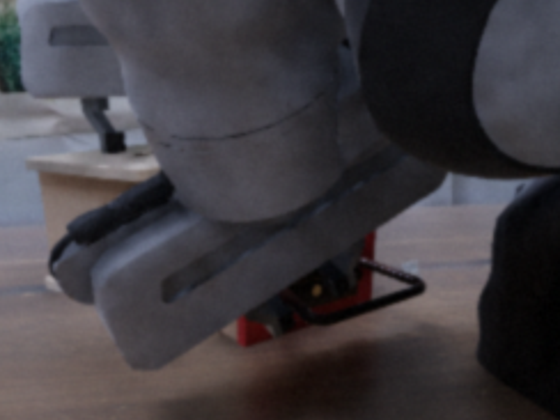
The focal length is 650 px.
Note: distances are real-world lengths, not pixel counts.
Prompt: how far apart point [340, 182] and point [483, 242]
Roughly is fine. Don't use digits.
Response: thirty-eight centimetres

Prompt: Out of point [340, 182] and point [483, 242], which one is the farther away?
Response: point [483, 242]

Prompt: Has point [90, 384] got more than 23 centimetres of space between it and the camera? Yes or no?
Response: yes

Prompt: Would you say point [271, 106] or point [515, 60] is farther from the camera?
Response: point [271, 106]

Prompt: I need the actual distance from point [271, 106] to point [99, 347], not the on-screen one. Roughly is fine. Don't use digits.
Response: twenty-seven centimetres

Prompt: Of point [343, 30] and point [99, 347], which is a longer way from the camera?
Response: point [99, 347]

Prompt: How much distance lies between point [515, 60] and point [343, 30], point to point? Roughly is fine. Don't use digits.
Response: twelve centimetres

